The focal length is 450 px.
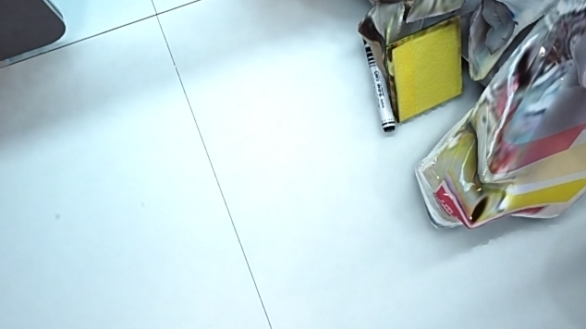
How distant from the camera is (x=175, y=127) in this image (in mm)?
526

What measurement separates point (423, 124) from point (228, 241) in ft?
0.878

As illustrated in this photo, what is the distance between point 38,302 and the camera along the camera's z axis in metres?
0.483

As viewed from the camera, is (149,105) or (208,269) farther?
(149,105)

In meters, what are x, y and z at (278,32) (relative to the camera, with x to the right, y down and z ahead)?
(-0.018, -0.166, 0.555)

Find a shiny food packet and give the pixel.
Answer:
[545,86]

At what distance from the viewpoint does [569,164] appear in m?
0.460

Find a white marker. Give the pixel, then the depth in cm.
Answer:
(376, 83), 53.3 cm

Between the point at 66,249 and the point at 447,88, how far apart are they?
1.552 feet

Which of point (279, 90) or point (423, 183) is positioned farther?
point (279, 90)

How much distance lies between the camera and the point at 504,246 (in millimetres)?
518

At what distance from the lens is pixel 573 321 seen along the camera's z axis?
0.506 metres

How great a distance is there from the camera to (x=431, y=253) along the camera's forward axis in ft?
1.682

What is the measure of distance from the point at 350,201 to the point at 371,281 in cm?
8.9

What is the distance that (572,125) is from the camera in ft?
1.426

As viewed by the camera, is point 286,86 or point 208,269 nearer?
point 208,269

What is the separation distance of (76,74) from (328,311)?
0.406 meters

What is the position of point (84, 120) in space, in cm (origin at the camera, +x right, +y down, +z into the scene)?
(-24.7, -5.2, 52.3)

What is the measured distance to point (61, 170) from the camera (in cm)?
51.1
